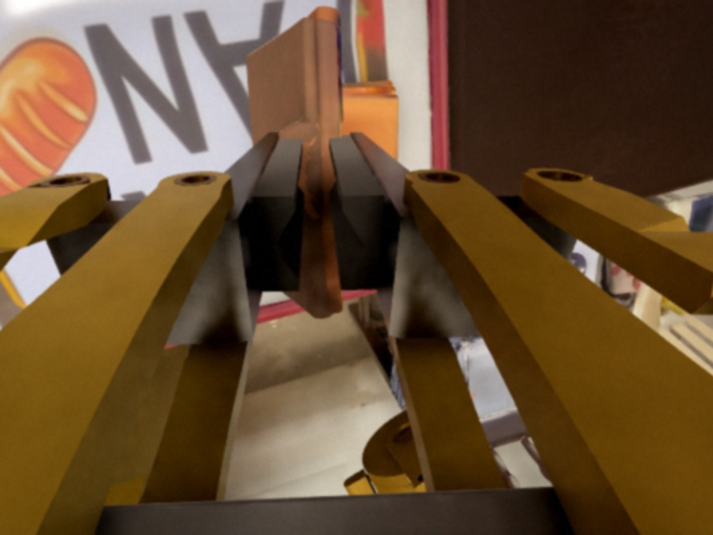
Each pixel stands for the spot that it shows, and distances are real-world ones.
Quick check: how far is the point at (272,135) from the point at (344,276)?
About 2.6 inches
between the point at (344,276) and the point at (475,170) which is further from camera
The point at (475,170)
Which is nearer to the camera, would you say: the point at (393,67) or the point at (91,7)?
The point at (91,7)
